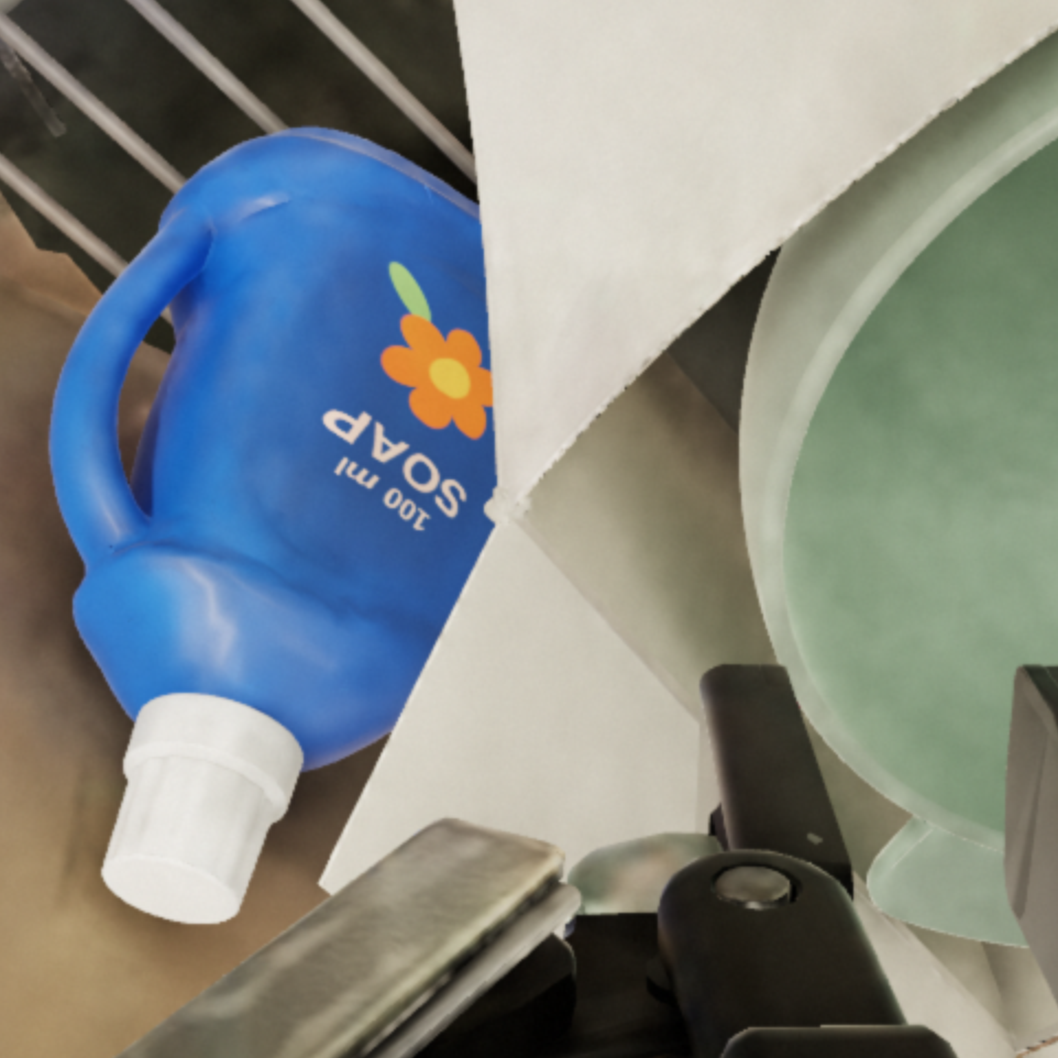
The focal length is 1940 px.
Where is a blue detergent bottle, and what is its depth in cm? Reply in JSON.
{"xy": [311, 405], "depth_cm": 28.0}
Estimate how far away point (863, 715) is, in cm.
23.2
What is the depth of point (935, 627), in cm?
25.4
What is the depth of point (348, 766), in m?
0.314
